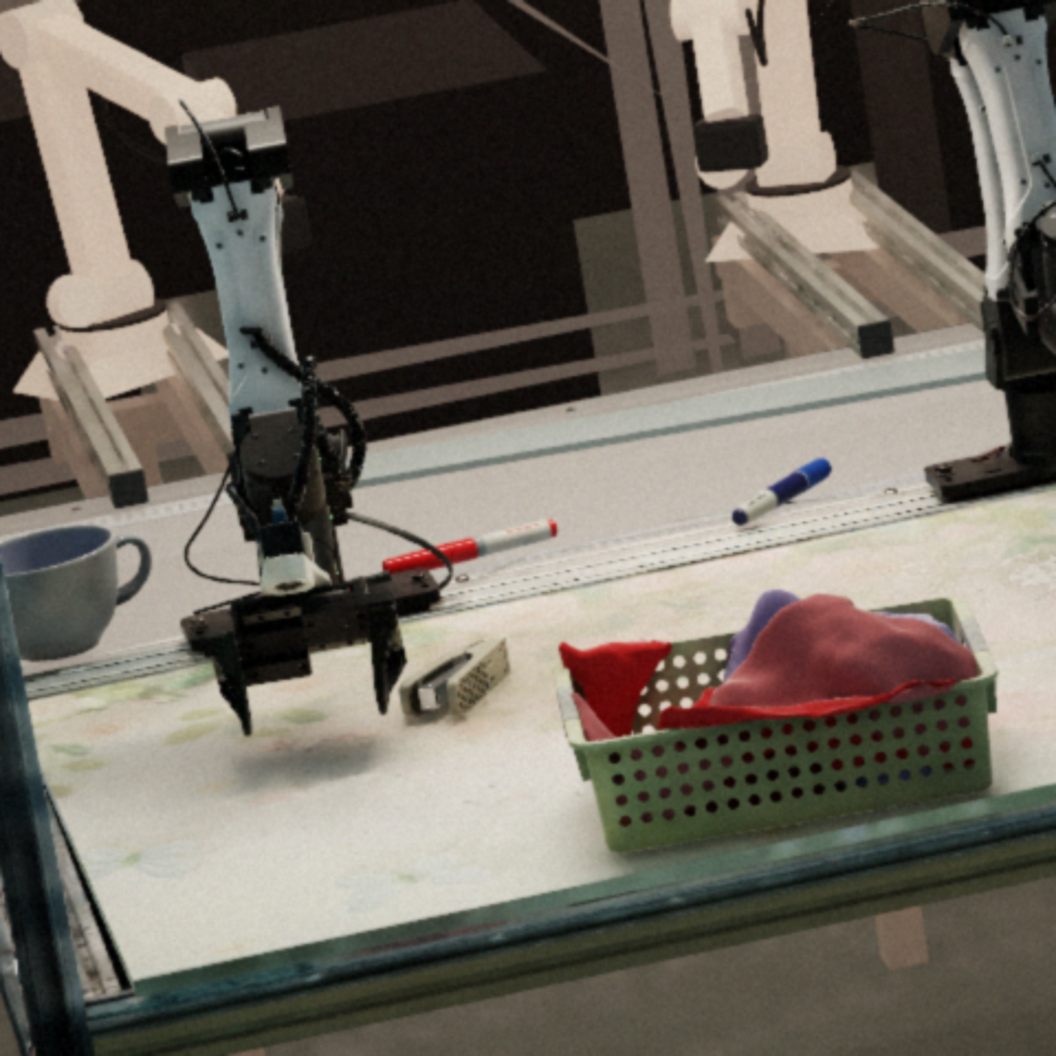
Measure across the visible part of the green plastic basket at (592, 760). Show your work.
True size ~ 28.9 cm
Edges: (576, 759), (996, 687)
Size in pixels = sqrt((996 - 576)**2 + (759 - 687)**2) = 426 px
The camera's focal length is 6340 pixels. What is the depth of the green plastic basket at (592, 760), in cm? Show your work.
Depth = focal length * true size / size in pixels = 6340 * 28.9 / 426 = 430.1 cm
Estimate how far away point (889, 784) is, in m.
4.319
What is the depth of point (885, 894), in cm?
425.9
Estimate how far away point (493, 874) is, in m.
4.320
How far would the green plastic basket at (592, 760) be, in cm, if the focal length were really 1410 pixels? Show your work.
Depth = focal length * true size / size in pixels = 1410 * 28.9 / 426 = 95.7 cm
